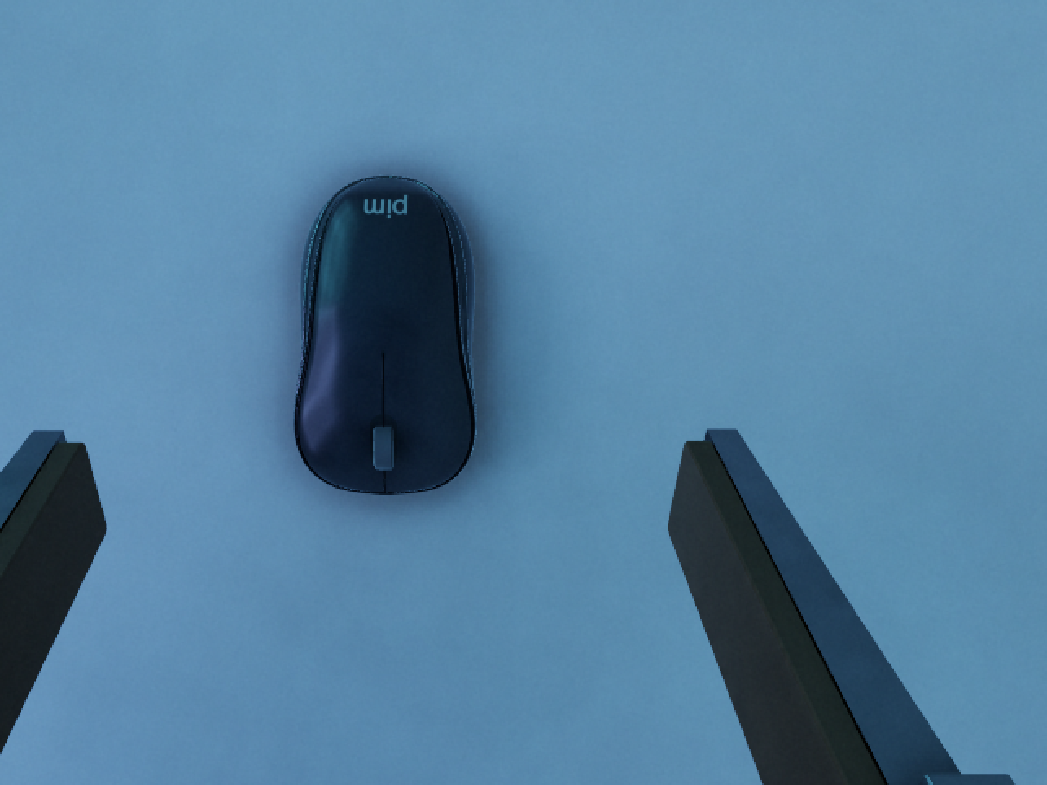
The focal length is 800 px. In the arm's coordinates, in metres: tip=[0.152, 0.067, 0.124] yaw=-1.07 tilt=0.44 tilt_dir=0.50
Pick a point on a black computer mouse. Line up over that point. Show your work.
Black computer mouse: at (373, 310)
Where the gripper would land: (406, 363)
Offset right in the picture: about -0.009 m
Offset up in the picture: about 0.016 m
Picture right, in the arm's axes = (cos(yaw), sin(yaw)) = (cos(-1.07), sin(-1.07)) = (0.480, -0.877)
Picture up, in the arm's axes = (-sin(yaw), cos(yaw)) = (0.877, 0.480)
Move = offset right * picture right + offset up * picture up = -0.009 * (0.480, -0.877) + 0.016 * (0.877, 0.480) = (0.010, 0.016) m
Goal = tip + move = (0.152, 0.067) + (0.010, 0.016) = (0.162, 0.083) m
Distance to move = sqrt(0.010^2 + 0.016^2) = 0.019 m
Already lined up (within 0.02 m)? 0.019 < 0.02, so yes
